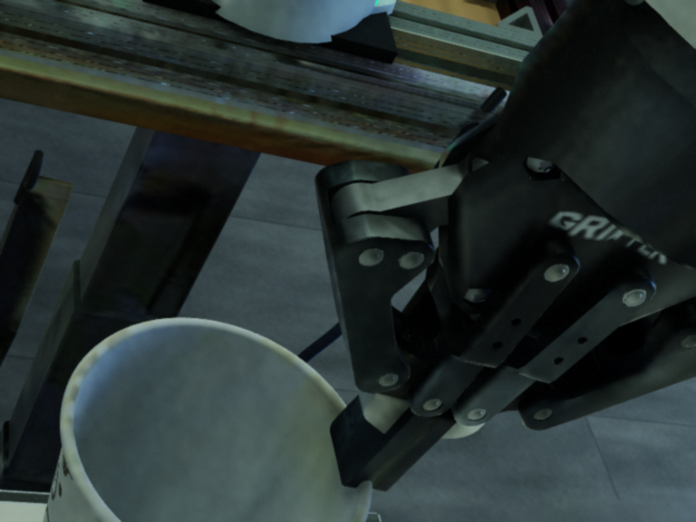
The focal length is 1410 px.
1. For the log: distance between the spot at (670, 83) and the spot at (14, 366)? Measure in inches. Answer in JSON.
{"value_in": 57.4}
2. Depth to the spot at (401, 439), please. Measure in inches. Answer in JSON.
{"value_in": 14.9}
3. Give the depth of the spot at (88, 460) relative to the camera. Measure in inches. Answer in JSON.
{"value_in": 16.7}
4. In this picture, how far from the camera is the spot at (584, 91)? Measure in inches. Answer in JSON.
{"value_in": 11.7}
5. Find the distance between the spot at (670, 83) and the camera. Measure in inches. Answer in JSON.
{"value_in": 11.2}
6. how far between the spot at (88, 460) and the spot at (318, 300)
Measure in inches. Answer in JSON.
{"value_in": 60.3}
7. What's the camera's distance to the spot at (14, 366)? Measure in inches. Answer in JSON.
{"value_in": 65.3}
